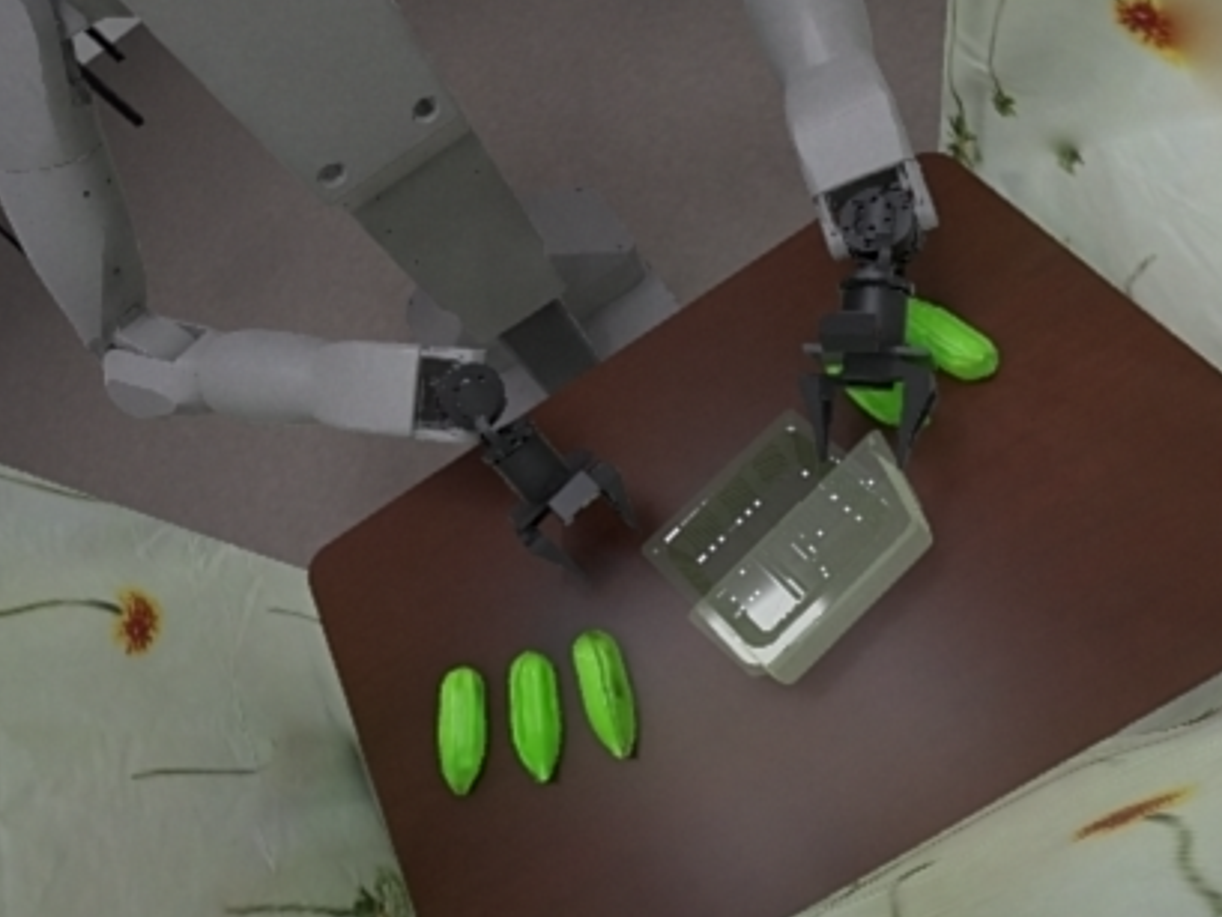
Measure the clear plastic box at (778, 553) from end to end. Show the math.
Actual span ≈ 22.4 cm
Edge pixels: (702, 630), (886, 445)
Span in the image = √((886 - 702)² + (630 - 445)²) = 261 px
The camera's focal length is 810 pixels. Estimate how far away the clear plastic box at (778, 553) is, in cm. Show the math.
Distance from the camera = focal length · actual span / span in the image = 810 · 22.4 / 261 = 69.5 cm
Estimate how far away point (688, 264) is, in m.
1.932
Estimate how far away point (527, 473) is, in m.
0.781
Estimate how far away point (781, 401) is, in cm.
94.8
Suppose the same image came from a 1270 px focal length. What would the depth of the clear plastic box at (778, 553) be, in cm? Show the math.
Distance from the camera = focal length · actual span / span in the image = 1270 · 22.4 / 261 = 109.0 cm
